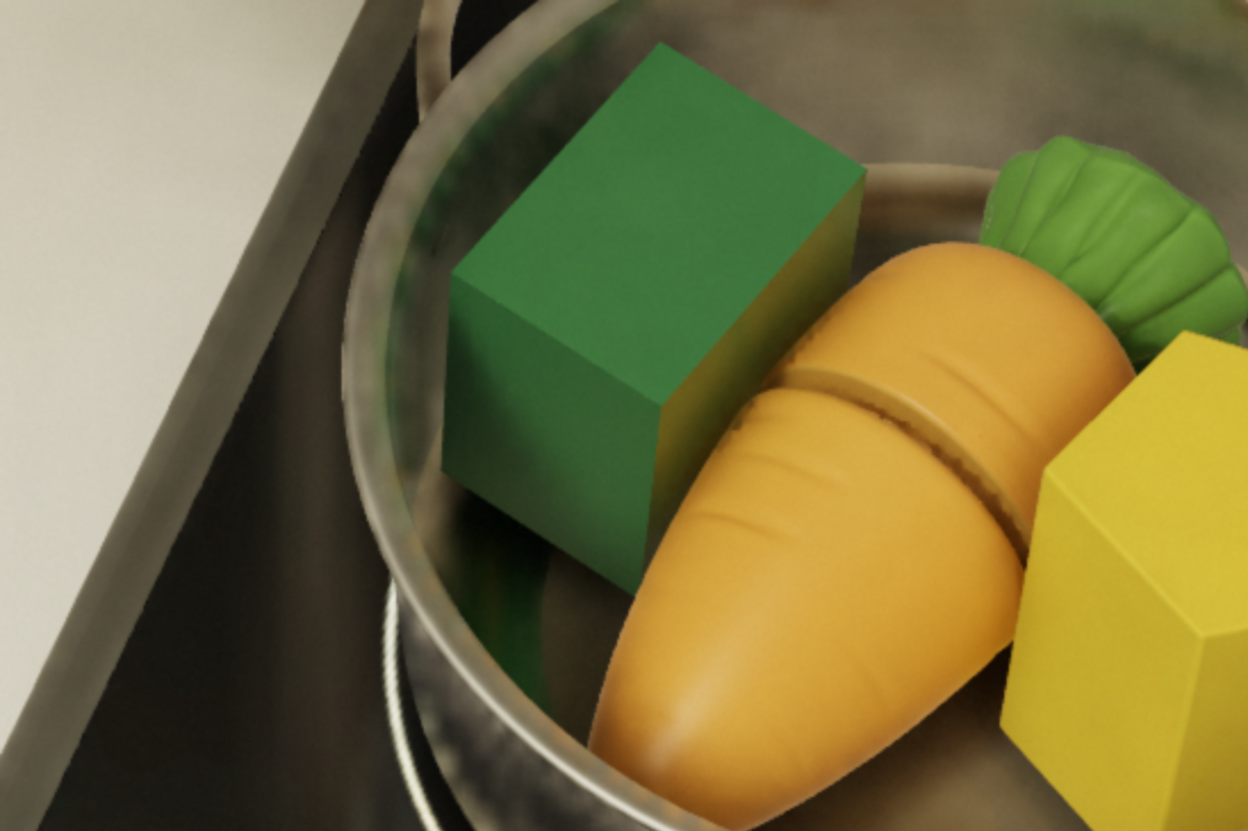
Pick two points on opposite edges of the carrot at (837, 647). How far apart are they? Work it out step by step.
Physical size ≈ 3.3 cm
Opposite edges: (660, 541), (937, 707)
Apparent size = √((937 - 660)² + (707 - 541)²) = 323 px
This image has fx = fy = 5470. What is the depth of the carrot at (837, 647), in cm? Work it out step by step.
Distance from the camera = focal length × physical size / apparent size = 5470 × 3.3 / 323 = 55.9 cm
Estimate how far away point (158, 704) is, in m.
0.573
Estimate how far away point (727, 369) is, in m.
0.556
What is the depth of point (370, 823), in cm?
56.7
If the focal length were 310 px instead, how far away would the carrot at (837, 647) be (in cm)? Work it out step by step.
Distance from the camera = focal length × physical size / apparent size = 310 × 3.3 / 323 = 3.2 cm
